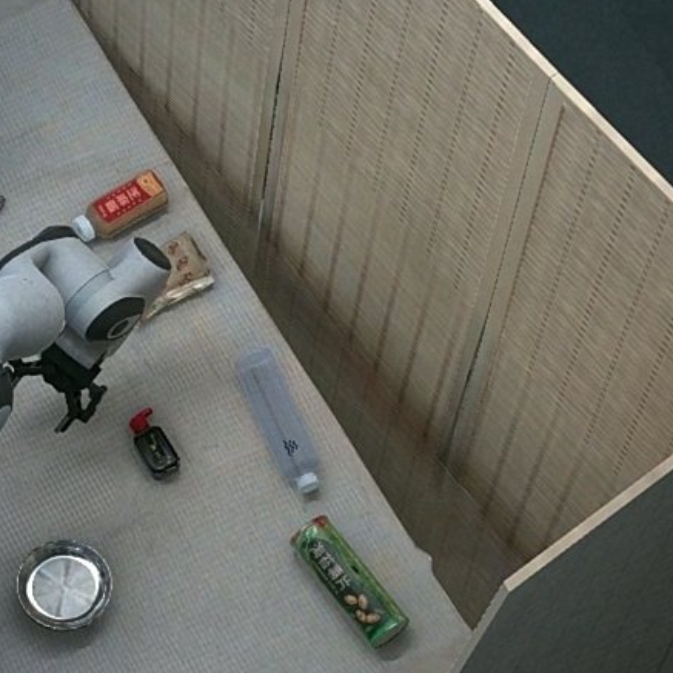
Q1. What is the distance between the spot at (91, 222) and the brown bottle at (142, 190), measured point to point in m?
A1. 0.09 meters

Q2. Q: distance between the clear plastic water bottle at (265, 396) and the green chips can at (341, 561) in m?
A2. 0.29 meters

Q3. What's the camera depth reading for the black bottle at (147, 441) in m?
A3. 4.27 meters

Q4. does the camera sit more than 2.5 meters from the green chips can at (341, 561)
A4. yes

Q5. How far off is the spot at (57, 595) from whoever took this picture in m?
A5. 4.15 meters

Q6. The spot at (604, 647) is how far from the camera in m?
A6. 4.01 meters

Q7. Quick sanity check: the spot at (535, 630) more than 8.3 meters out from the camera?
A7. no

